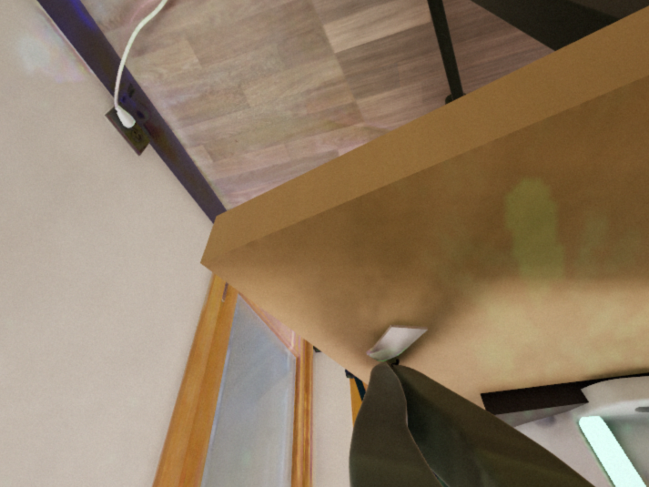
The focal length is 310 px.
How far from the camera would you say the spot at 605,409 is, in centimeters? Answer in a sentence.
From where the picture was taken, the spot at 605,409 is about 15.6 cm away.
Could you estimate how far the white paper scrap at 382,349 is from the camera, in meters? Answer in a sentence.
The white paper scrap at 382,349 sits 0.131 m from the camera.
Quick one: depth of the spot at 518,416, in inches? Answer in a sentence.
From the viewpoint of this photo, the spot at 518,416 is 7.1 in away.
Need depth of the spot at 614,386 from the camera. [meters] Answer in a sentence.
The estimated depth of the spot at 614,386 from the camera is 0.153 m.
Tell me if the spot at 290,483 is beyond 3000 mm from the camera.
no
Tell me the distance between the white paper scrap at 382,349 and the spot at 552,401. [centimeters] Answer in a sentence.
Measured point to point, the white paper scrap at 382,349 and the spot at 552,401 are 10.6 cm apart.
